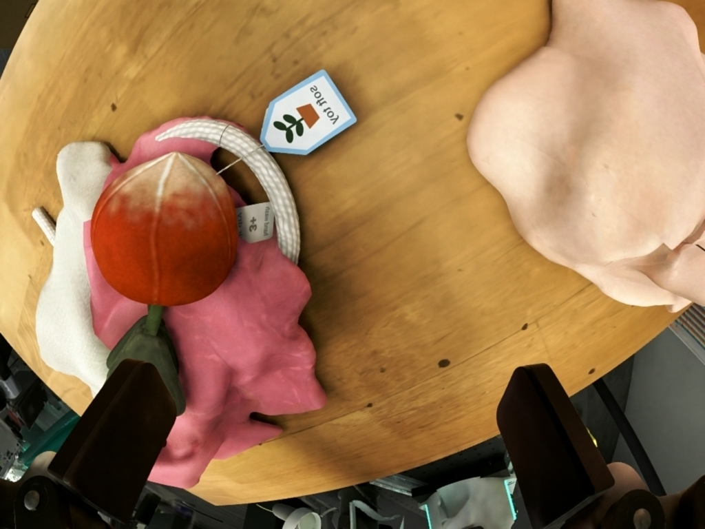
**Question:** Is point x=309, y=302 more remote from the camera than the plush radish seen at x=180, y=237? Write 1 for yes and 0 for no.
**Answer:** 1

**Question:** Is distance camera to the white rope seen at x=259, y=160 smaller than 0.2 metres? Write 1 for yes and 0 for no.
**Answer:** 1

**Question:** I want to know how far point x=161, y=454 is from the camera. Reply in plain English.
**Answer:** That's 0.203 metres.

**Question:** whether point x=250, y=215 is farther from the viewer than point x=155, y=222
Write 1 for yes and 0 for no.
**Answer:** 1

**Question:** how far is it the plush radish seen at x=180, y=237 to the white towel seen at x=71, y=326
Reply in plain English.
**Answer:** About 0.133 metres, straight-line.

